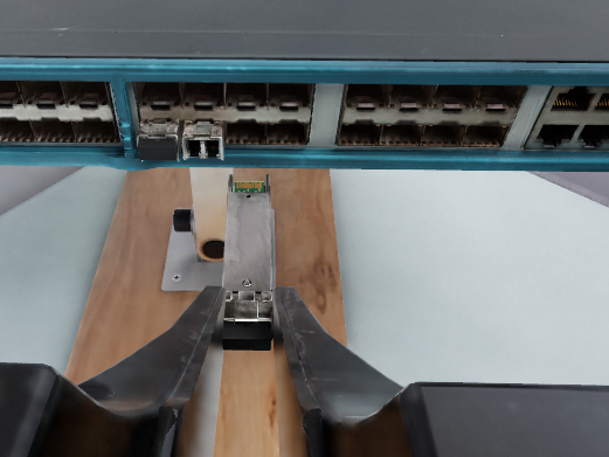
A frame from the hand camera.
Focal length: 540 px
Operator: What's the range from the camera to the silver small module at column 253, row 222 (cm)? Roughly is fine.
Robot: The silver small module at column 253, row 222 has a depth from the camera of 16 cm.
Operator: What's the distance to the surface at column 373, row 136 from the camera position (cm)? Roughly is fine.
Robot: The distance between the lens and the surface at column 373, row 136 is 20 cm.
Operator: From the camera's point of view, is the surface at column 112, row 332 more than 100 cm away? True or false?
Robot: False
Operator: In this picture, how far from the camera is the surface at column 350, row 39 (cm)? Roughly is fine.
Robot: Measured from the camera, the surface at column 350, row 39 is 18 cm away.
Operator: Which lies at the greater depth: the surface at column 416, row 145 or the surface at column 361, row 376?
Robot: Checking the surface at column 416, row 145 against the surface at column 361, row 376, the farther from the camera turns out to be the surface at column 416, row 145.
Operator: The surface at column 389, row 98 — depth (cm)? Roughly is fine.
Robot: In camera coordinates, the surface at column 389, row 98 has a depth of 18 cm.
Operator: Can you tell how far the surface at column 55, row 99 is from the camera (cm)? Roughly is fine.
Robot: The estimated depth of the surface at column 55, row 99 from the camera is 17 cm.
